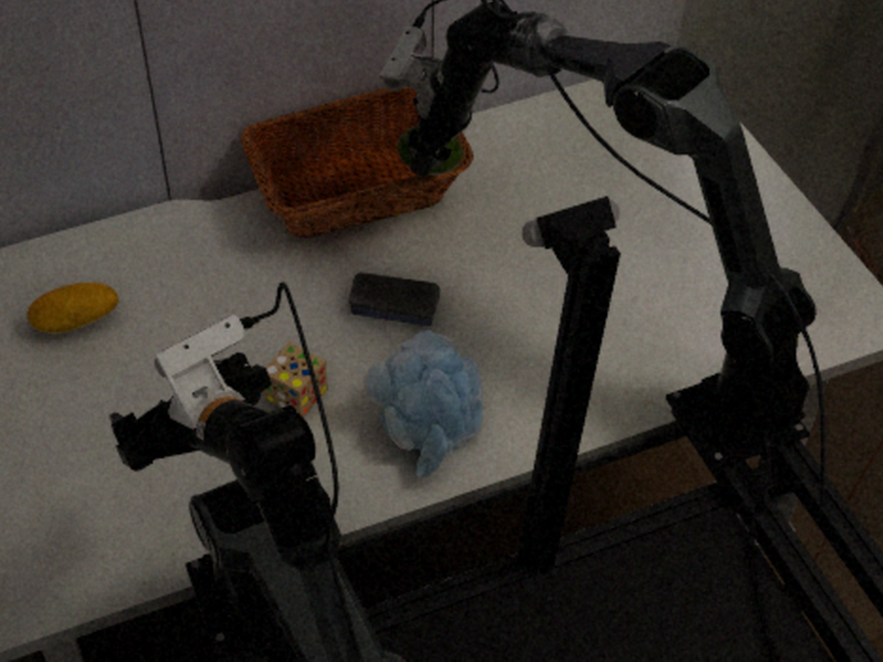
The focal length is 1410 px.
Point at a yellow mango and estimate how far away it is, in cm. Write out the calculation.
Location: (102, 300)
Edges: (28, 321), (115, 292)
Apparent size = √((115 − 28)² + (321 − 292)²) = 92 px
Real size ≈ 11.6 cm
Distance from the camera = focal length × real size ÷ apparent size = 1410 × 11.6 ÷ 92 = 177.8 cm
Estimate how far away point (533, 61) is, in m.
1.532
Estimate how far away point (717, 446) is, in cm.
160.2
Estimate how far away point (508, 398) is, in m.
1.720
